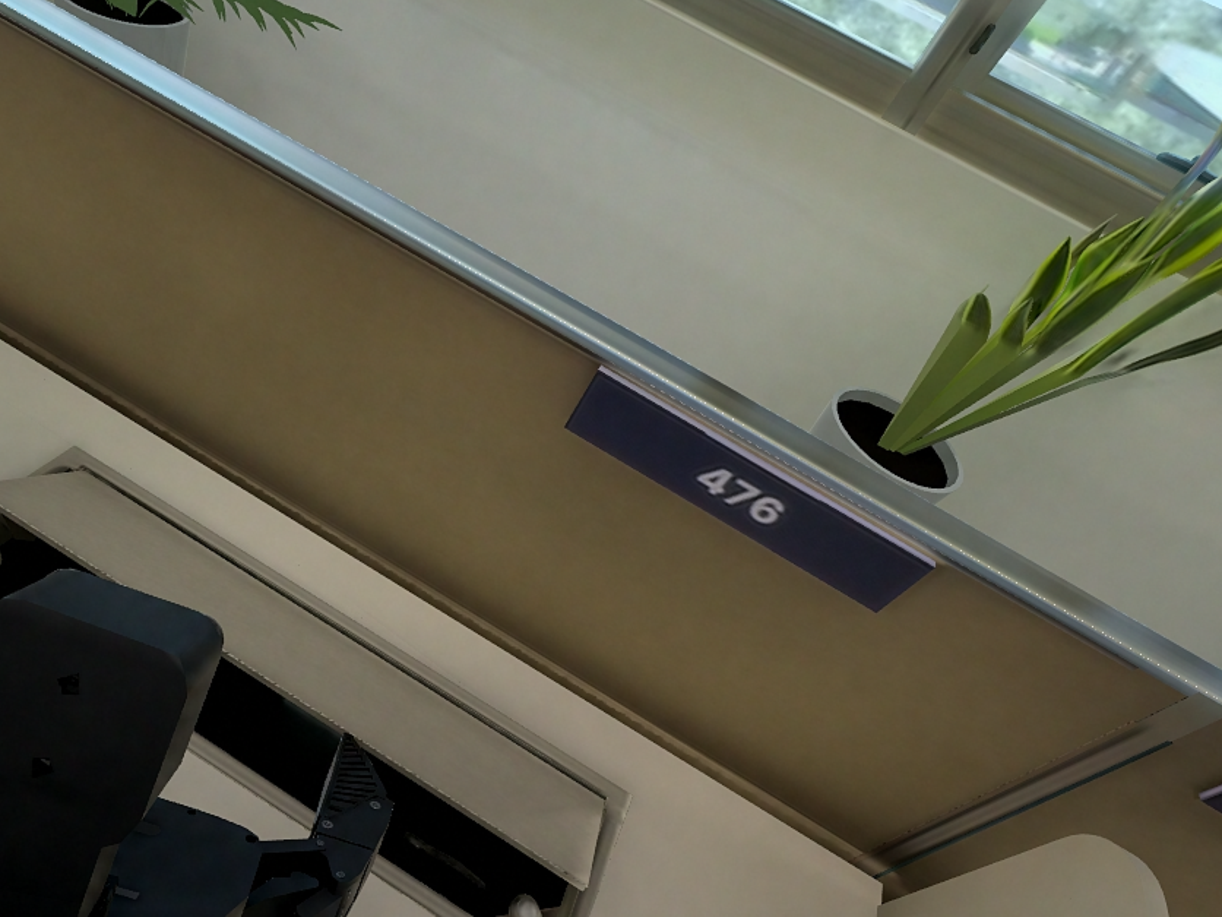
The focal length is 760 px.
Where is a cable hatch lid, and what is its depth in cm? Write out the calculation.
Position in the image: (450, 756)
Edge pixels: (26, 476), (595, 846)
Size in the image = √((595 - 26)² + (846 - 476)²) = 679 px
Actual size ≈ 46.1 cm
Depth = focal length · actual size / size in the image = 760 · 46.1 / 679 = 51.6 cm
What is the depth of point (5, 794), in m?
0.167
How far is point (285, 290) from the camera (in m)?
0.523
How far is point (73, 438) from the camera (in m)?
0.611
